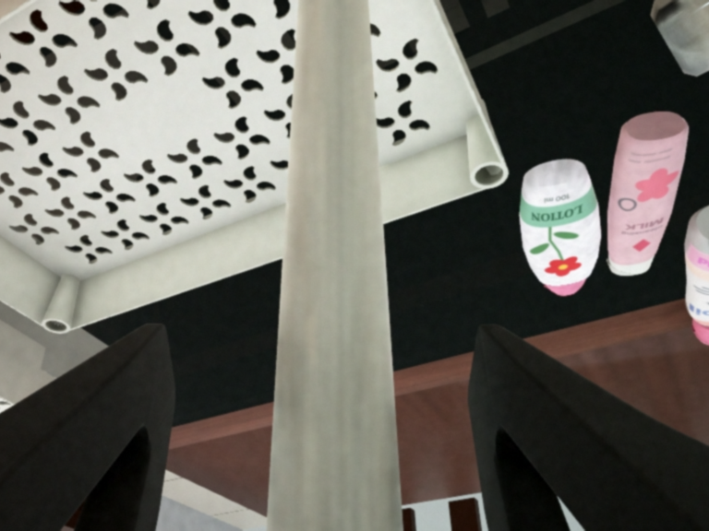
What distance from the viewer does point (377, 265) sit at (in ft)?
0.32

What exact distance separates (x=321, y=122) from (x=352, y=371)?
4.9cm

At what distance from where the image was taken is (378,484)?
0.245 feet

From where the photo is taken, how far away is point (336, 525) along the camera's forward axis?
7.0 cm

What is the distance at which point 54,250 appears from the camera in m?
0.43

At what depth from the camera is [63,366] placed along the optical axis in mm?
502

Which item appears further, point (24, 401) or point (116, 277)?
point (116, 277)

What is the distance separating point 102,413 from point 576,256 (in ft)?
1.31

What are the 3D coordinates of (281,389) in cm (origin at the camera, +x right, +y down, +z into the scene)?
(-1.0, 1.6, 8.4)

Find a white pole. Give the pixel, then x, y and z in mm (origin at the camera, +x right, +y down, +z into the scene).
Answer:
(331, 110), at (-4, -28, 113)

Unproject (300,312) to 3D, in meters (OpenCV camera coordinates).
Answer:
(-0.008, 0.007, 0.088)

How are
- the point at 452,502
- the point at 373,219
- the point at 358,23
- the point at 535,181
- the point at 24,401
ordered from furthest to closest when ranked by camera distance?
1. the point at 452,502
2. the point at 535,181
3. the point at 358,23
4. the point at 373,219
5. the point at 24,401

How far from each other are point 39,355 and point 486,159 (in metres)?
0.37

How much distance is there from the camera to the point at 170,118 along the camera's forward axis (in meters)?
0.34

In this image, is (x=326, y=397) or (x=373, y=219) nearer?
(x=326, y=397)

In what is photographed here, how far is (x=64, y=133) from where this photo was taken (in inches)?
13.74

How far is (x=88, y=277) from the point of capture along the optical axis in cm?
45.5

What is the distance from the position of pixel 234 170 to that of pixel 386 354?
0.30 metres

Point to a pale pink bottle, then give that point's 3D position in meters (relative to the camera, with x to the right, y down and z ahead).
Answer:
(657, 182), at (0.173, -0.048, 0.376)
